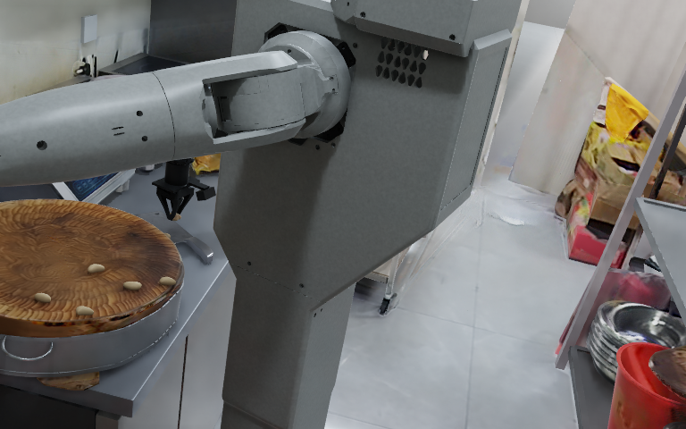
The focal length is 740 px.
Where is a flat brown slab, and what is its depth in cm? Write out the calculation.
Pixel: (90, 381)
Edge pixels: (45, 385), (98, 380)
Size in pixels = sqrt((98 - 45)^2 + (385 - 380)^2) = 53 px
Actual size: about 9.0 cm
Distance = focal length * actual size / size in pixels = 740 * 9.0 / 53 = 125.7 cm
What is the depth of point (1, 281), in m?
1.350
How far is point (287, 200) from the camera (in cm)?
118.5
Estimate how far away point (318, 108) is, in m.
1.029
